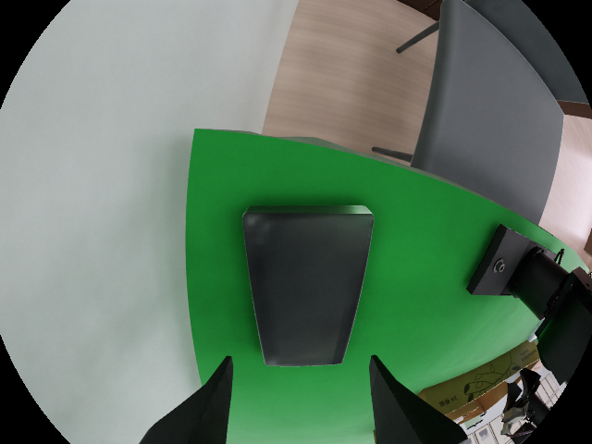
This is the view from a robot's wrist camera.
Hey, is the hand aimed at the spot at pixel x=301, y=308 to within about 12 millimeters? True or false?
False
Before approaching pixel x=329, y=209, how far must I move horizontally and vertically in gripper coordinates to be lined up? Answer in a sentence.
It's 16 millimeters right and 102 millimeters up in the gripper's frame.
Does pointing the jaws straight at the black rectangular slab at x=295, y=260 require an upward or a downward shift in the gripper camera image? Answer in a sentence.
To line up on the black rectangular slab at x=295, y=260, the camera view shows the gripper should go up.
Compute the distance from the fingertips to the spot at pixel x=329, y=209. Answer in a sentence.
The spot at pixel x=329, y=209 is located 106 millimeters from the end effector's fingertips.
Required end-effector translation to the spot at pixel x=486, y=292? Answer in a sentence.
The three-part move needed to put the fingertips on the spot at pixel x=486, y=292 is 195 millimeters right, 18 millimeters up and 46 millimeters forward.
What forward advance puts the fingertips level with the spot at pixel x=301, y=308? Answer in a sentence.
The gripper's remaining advance to be level with the spot at pixel x=301, y=308 is 39 millimeters.
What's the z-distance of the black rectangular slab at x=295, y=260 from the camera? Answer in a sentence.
Looking through the camera, the black rectangular slab at x=295, y=260 is about 134 millimeters away.
